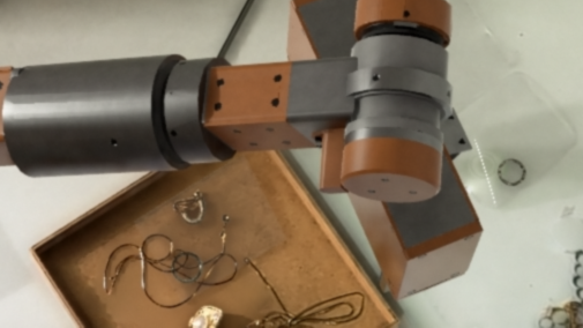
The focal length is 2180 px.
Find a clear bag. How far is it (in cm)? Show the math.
Pixel: (531, 144)
Opposite edges: (529, 113), (553, 199)
Apparent size = √((553 − 529)² + (199 − 113)²) = 89 px
Physical size ≈ 5.8 cm
Depth = focal length × physical size / apparent size = 2180 × 5.8 / 89 = 142.1 cm
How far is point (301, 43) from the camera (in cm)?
119.7
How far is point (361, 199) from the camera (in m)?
1.19
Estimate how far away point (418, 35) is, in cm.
102.0
